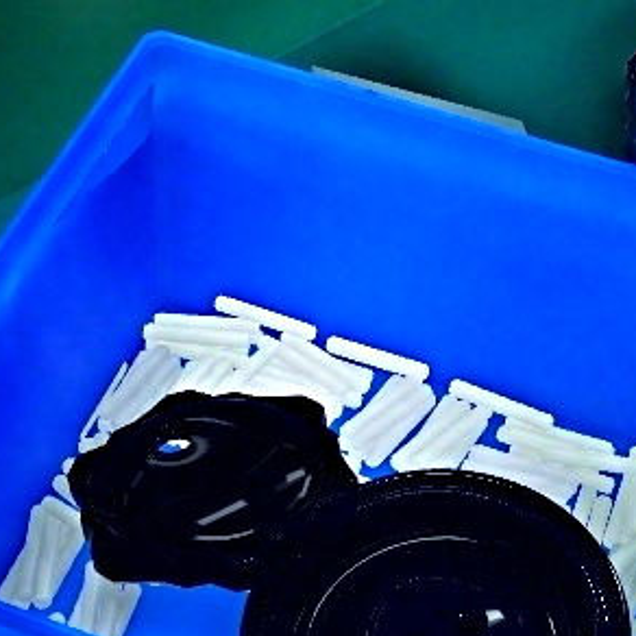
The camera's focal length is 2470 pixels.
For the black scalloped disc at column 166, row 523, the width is 4.9 centimeters.
